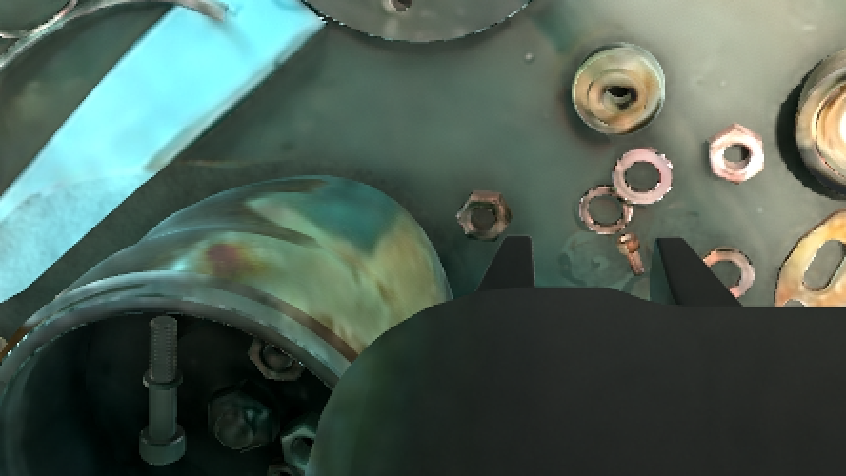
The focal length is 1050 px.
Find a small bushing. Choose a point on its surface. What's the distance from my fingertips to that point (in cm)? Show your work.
Where the fingertips would meet: pixel (590, 261), depth ~ 15.9 cm
Small bushing: pixel (629, 109), depth ~ 23.0 cm
Ahead = object depth - fingertip depth = 23.0 - 15.9 = 7.1 cm
Right of the fingertips ~ 1.6 cm
Down from the fingertips ~ -2.8 cm
Distance = sqrt(ahead**2 + right**2 + down**2) = sqrt(7.1**2 + 1.6**2 + (-2.8)**2) = 7.8 cm
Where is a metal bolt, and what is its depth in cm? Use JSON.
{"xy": [162, 374], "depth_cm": 23.1}
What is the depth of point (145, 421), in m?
0.247
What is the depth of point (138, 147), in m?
0.267
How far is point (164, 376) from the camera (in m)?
0.232
